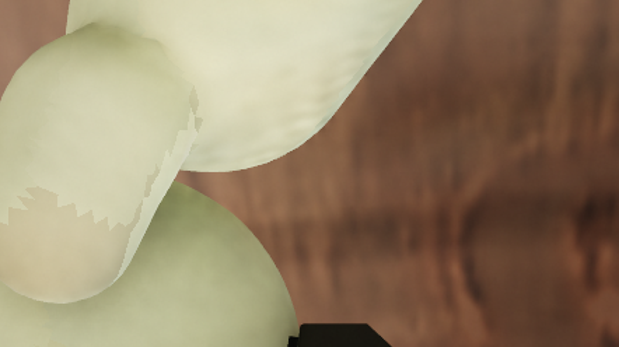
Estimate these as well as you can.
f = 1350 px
Question: Using depth, how far is the spot at pixel (105,72) from the spot at pixel (297,251), in cm?
Answer: Around 11.1 centimeters.

Question: What's the depth of the spot at pixel (311,52) in this frame, in cm?
Answer: Around 8.1 centimeters.

Question: From where the camera stands, is the spot at pixel (105,72) or the spot at pixel (297,251) closer?
Answer: The spot at pixel (105,72).

Question: Let me know whether the spot at pixel (178,41) is farther from the camera than 6 centimeters. (yes/no)
Answer: Yes.

Question: The spot at pixel (172,210) or the spot at pixel (21,4): which one is nearer the camera?
Answer: The spot at pixel (172,210).

Question: Estimate the real-world distance between the spot at pixel (178,41) and the spot at pixel (172,210). Answer in cm.
Answer: Around 2.1 centimeters.

Question: Please tell me the depth of the spot at pixel (341,158) as seen from the camera. Answer in cm.
Answer: Around 17.6 centimeters.

Question: what's the real distance the spot at pixel (341,158) to the spot at pixel (21,4)
Answer in cm.
Answer: Around 4.6 centimeters.

